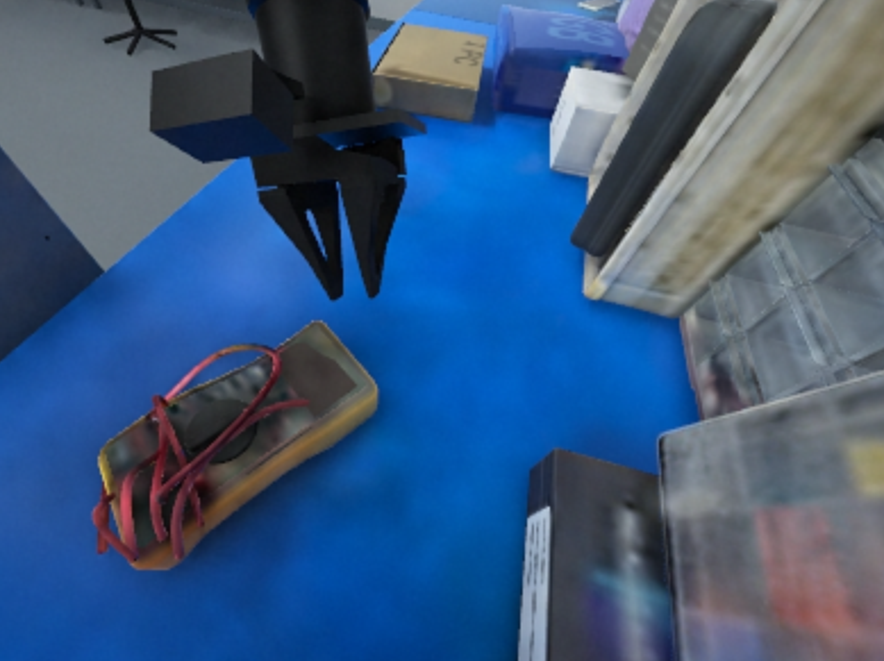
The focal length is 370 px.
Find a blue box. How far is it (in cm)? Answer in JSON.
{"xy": [526, 57], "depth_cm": 56.8}
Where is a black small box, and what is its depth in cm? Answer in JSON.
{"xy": [587, 521], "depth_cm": 21.7}
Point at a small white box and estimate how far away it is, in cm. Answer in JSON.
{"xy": [591, 114], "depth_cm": 46.9}
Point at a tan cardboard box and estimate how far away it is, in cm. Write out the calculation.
Location: (410, 71)
Edge pixels: (377, 62), (479, 80)
Size in the image = sqrt((479 - 377)**2 + (80 - 62)**2) = 104 px
Physical size ~ 16.5 cm
Depth = focal length * physical size / size in the image = 370 * 16.5 / 104 = 58.7 cm
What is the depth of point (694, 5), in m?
0.364
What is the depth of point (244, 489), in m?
0.229
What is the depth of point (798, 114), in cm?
22.5
